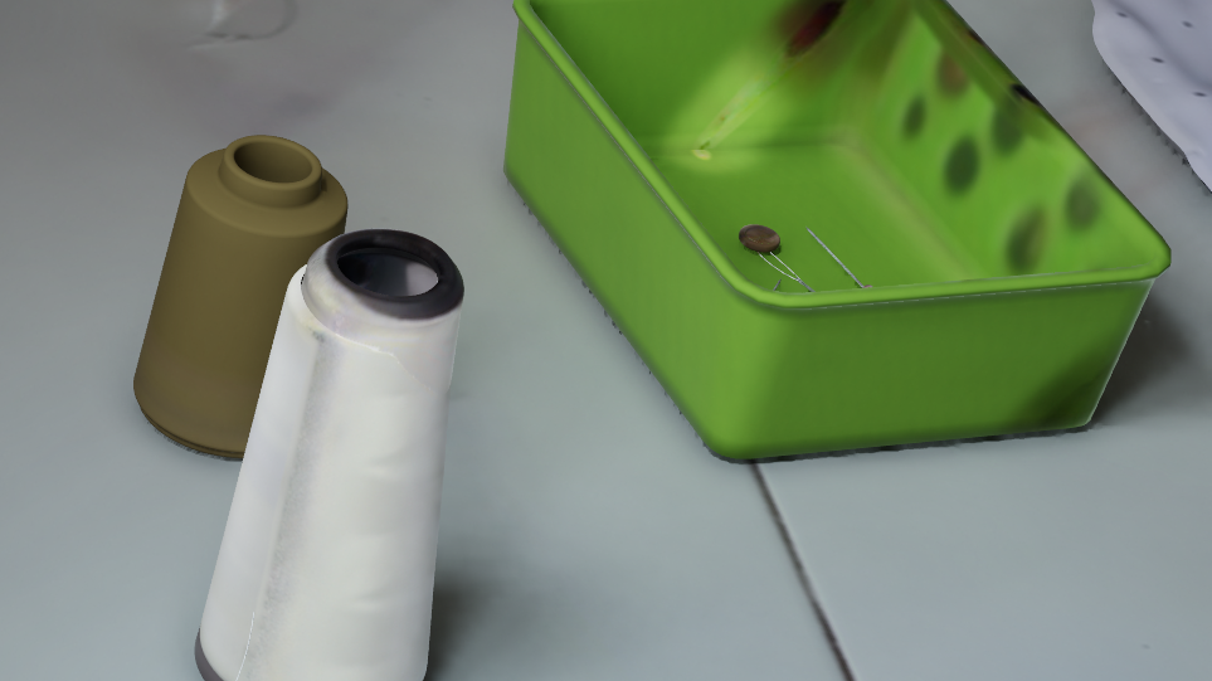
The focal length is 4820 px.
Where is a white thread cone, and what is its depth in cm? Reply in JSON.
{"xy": [296, 624], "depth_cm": 103.4}
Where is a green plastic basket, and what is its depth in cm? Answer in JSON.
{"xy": [1028, 327], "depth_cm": 117.6}
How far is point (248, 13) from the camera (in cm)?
131.0
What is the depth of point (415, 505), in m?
1.027
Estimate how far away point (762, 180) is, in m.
1.281
